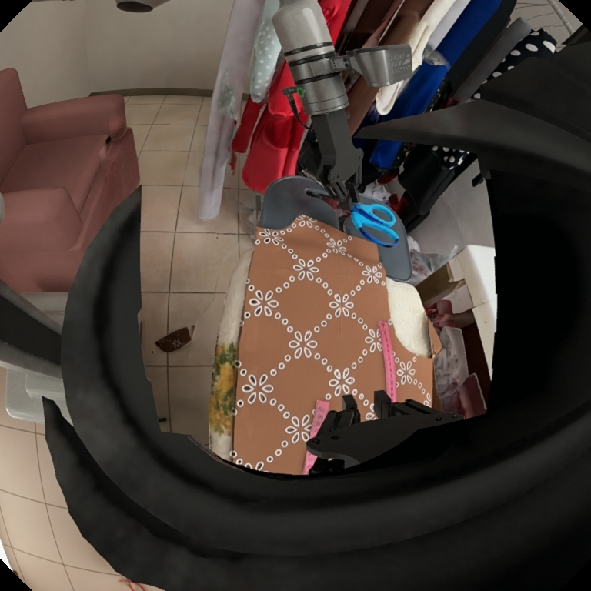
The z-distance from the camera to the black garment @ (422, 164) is 89.3 cm.
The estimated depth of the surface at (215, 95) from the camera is 71.1 cm.
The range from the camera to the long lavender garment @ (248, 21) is 47.1 cm.
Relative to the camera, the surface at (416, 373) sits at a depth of 37.9 cm.
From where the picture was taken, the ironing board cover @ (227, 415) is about 28.8 cm away.
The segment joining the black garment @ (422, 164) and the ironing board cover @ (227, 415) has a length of 105.5 cm.
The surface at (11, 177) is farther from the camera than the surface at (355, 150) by 25.9 cm.
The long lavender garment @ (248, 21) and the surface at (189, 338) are 120.4 cm apart.
